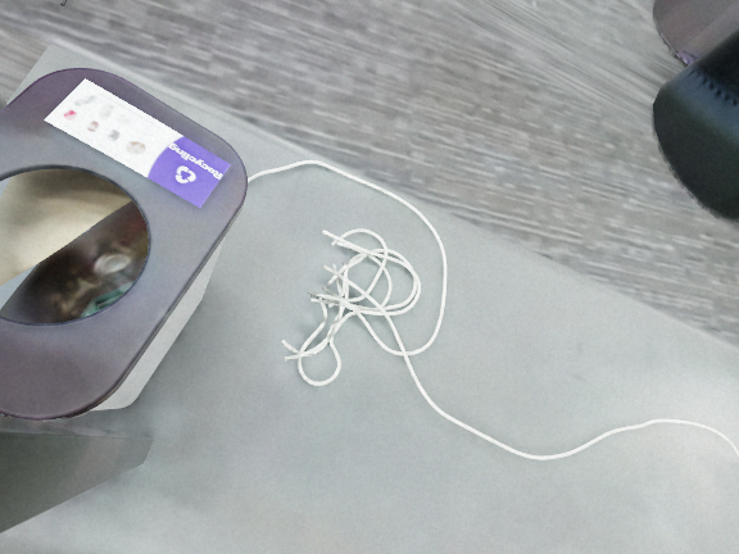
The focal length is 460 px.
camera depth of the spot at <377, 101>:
5 feet
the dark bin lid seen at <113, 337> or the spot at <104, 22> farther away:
the spot at <104, 22>
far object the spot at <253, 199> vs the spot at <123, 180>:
the spot at <253, 199>
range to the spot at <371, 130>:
5 feet
